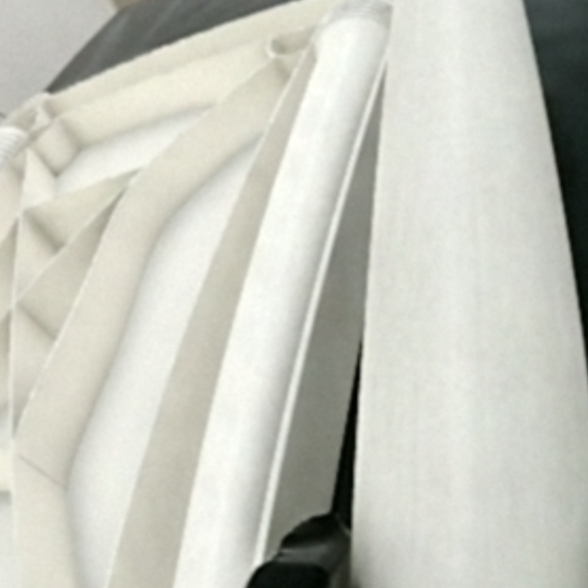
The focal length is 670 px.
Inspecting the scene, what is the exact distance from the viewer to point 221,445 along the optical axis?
214 millimetres

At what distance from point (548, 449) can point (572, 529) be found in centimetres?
1.1

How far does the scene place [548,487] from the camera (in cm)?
7.8

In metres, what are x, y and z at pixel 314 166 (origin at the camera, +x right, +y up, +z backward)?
(0.008, 0.056, -0.293)

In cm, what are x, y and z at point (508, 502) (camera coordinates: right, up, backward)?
(2.6, -2.6, -7.7)

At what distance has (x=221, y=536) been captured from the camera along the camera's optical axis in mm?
194

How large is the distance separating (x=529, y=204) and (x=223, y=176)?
1.018ft

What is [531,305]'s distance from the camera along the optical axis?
0.307 ft

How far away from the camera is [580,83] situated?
1.088 feet

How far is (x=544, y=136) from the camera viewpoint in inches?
4.77

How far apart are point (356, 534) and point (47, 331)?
0.307 m

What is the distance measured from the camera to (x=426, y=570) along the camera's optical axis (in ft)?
0.248

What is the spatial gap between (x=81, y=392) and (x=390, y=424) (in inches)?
9.57

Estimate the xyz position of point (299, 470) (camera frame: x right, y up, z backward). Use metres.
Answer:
(0.001, -0.055, -0.205)

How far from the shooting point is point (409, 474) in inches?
3.31

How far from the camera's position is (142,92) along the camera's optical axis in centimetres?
48.6
